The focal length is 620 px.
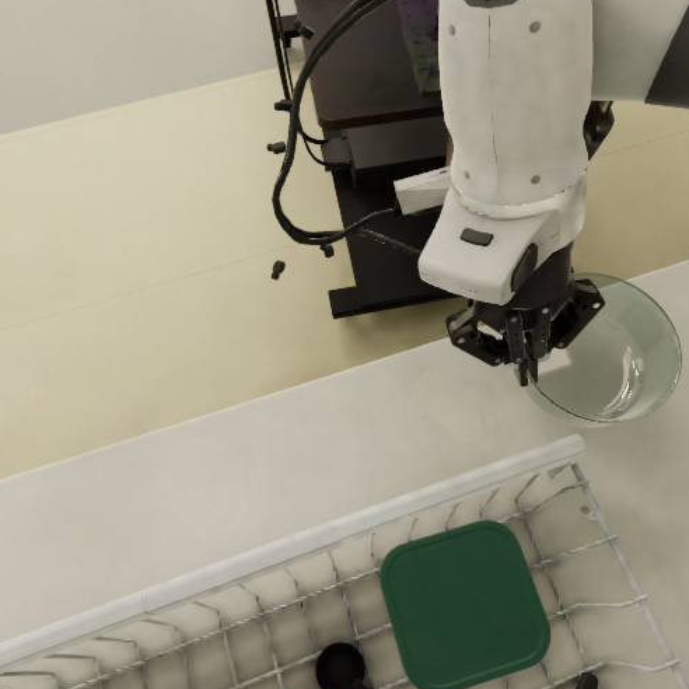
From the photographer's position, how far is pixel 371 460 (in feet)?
1.96

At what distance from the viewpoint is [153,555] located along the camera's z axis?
56.7 centimetres

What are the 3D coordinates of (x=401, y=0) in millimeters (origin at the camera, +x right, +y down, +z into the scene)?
(82, -489, 883)

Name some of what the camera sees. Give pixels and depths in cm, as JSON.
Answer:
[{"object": "black measuring spoon", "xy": [333, 674], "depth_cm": 51.9}, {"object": "white wire dish rack", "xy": [268, 558], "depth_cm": 43.6}]

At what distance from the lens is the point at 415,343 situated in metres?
1.56

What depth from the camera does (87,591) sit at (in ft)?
1.82

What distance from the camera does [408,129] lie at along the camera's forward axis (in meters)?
1.58

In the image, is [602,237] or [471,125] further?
[602,237]

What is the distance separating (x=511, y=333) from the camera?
0.50 meters

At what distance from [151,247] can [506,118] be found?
1480 mm

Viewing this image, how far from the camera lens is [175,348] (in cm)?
156.6

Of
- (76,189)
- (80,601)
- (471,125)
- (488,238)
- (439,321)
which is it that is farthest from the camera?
(76,189)

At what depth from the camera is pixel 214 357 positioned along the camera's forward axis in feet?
5.10

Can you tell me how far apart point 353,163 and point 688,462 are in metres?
1.15

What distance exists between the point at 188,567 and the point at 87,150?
158.3 cm

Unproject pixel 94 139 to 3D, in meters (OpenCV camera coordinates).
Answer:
(-0.725, -0.596, 1.832)

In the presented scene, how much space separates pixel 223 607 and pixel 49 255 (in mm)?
1396

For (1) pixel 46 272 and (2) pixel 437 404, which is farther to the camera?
(1) pixel 46 272
